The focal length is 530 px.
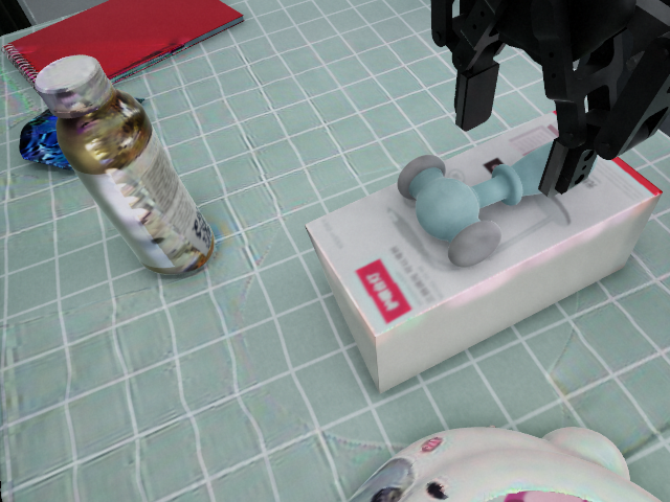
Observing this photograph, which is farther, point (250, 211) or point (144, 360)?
point (250, 211)

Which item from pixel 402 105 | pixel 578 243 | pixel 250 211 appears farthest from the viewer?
pixel 402 105

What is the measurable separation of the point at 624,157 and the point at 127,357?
446mm

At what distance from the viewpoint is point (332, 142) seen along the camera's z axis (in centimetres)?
51.9

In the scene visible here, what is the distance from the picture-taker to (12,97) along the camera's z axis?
0.622 meters

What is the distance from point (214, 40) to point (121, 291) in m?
0.366

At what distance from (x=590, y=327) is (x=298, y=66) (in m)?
0.412

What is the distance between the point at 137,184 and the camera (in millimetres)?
359

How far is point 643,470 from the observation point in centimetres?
31.6

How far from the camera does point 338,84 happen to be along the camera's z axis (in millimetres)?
575

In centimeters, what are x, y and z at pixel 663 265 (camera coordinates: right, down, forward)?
(24.5, 1.1, 39.9)

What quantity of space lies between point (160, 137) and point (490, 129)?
330 mm

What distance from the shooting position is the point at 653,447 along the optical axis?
1.061 feet

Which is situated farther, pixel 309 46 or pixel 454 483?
pixel 309 46

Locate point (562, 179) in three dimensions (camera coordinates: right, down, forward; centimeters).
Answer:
(11.4, -3.6, 26.6)

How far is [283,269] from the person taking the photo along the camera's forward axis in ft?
1.418

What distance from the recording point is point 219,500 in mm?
330
